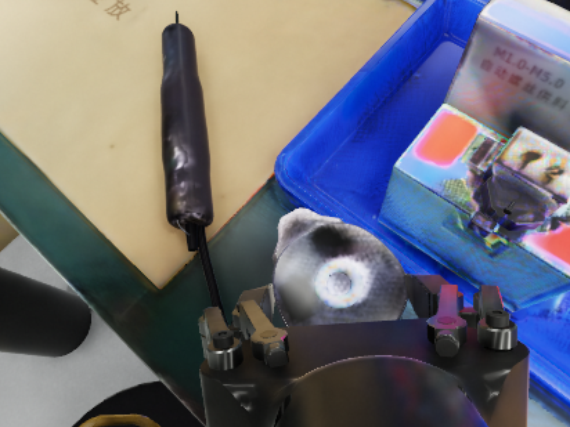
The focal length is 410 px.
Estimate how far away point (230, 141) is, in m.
0.368
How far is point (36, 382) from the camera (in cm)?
80.1
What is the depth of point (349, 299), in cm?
21.4
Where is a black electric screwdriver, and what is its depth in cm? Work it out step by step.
Location: (181, 82)
Edges: (160, 125), (205, 122)
Size in pixels = sqrt((205 - 160)^2 + (125 - 122)^2) = 45 px
Real size: about 3.6 cm
Distance from the camera = focal length * real size / size in pixels = 410 * 3.6 / 45 = 32.8 cm
